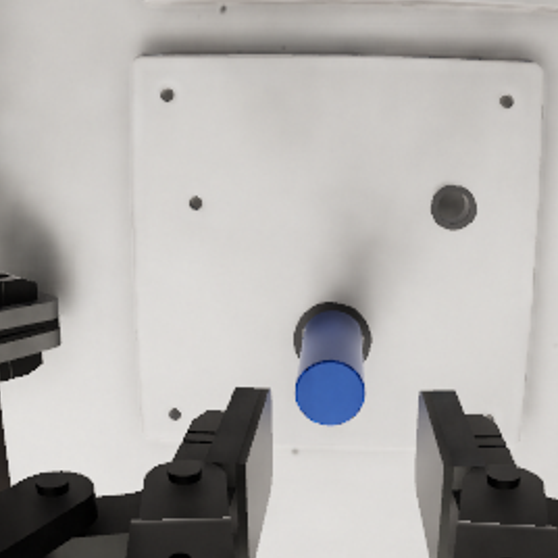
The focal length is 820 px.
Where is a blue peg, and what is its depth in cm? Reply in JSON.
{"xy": [338, 375], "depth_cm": 18.4}
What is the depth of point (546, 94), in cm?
21.7
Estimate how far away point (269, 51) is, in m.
0.22
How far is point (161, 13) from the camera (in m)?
0.21
